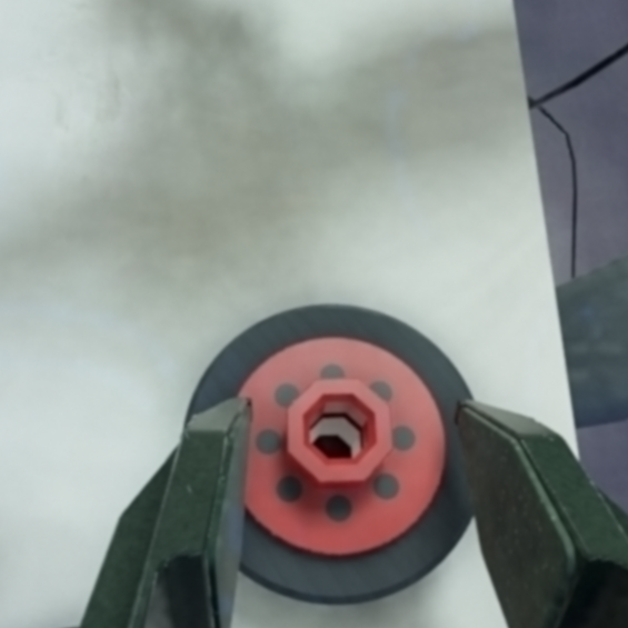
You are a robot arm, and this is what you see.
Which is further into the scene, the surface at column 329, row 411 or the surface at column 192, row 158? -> the surface at column 192, row 158
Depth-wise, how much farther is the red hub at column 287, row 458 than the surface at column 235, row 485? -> 0.035 m
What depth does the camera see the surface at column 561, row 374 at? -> 0.164 m
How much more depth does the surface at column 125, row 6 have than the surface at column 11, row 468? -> 0.066 m
